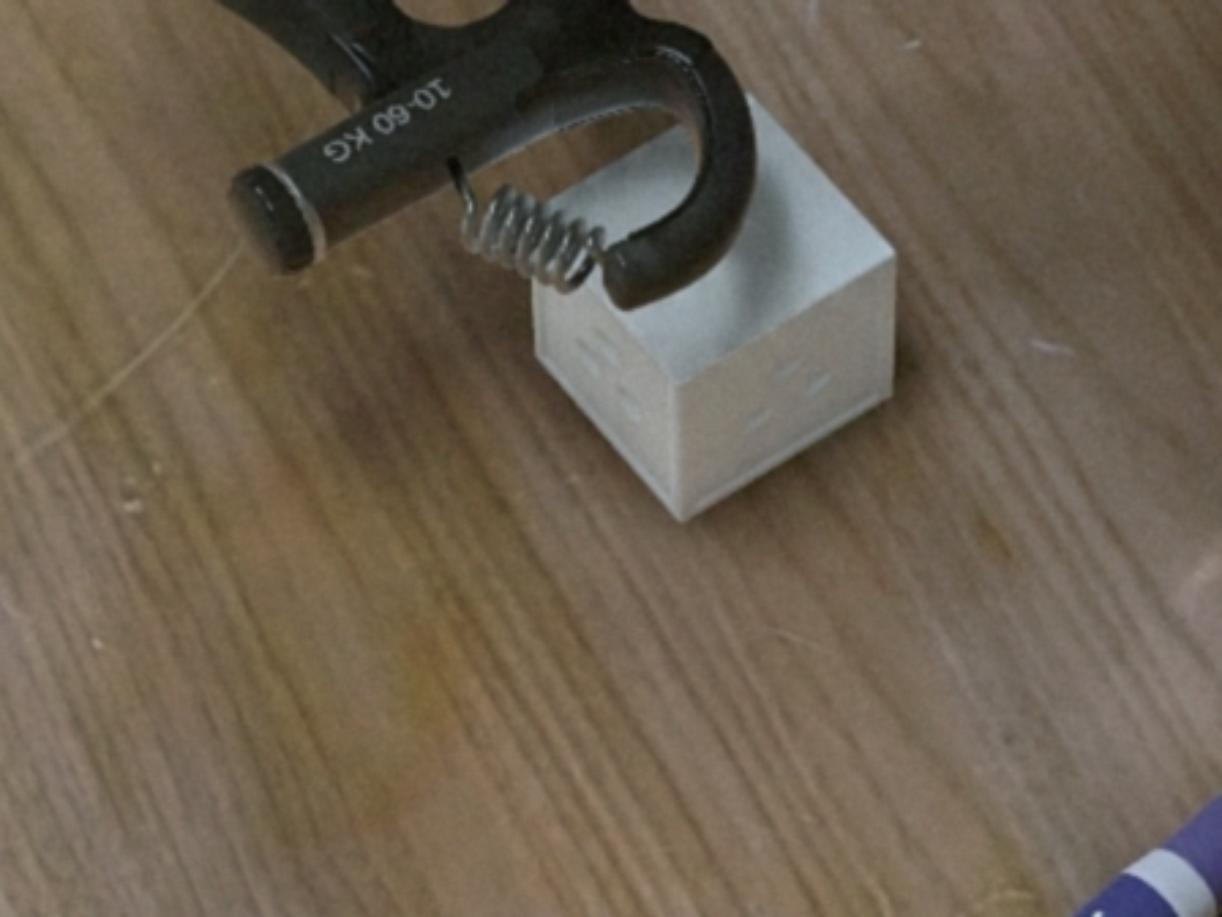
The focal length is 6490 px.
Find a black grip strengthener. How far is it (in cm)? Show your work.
Location: (475, 69)
Opposite edges: (283, 155), (757, 155)
Apparent size = 757 - 283 = 474 px
True size: about 9.1 cm
Depth = focal length * true size / apparent size = 6490 * 9.1 / 474 = 124.6 cm
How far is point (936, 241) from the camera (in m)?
1.353
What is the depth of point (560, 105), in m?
1.259
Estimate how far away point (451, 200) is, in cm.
136.5
